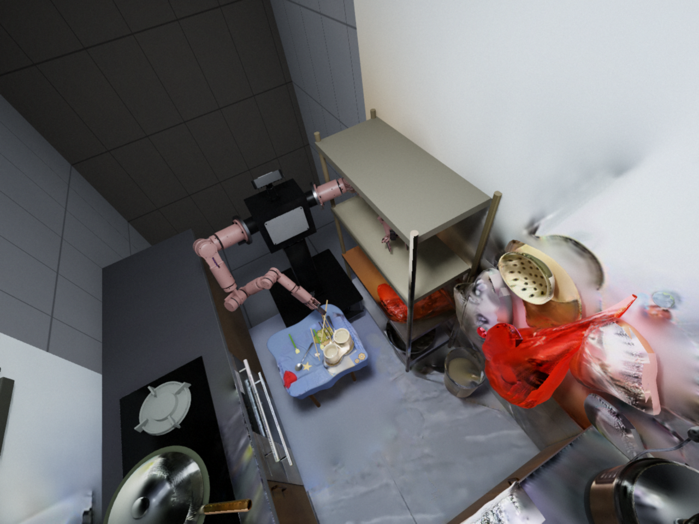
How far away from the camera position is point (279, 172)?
4.818ft

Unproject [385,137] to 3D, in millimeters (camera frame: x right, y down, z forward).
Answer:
(175, -602, 1490)

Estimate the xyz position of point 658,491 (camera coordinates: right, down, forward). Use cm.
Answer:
(79.1, 58.8, 79.2)

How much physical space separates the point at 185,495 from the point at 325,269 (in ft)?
5.250

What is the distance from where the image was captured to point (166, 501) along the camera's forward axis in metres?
0.995

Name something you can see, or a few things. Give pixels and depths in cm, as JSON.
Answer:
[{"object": "cylindrical container", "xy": [471, 367], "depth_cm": 193.1}, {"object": "cream double utensil holder", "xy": [338, 350], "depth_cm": 165.8}, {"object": "wok", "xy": [241, 504], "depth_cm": 96.9}]

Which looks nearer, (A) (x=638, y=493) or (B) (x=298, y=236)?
(A) (x=638, y=493)

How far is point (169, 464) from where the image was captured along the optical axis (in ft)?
3.537

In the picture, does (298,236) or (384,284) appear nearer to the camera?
(298,236)

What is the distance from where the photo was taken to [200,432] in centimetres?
130.7

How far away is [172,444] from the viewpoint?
129.2 cm

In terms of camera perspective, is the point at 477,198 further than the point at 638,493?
Yes

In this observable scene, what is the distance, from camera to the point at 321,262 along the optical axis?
245.0cm

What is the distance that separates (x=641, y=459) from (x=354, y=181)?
129.0 centimetres

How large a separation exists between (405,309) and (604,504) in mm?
1129

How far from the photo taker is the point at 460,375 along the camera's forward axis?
191.3 centimetres

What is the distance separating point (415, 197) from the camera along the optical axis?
120.9 cm

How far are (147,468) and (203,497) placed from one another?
22.8 centimetres
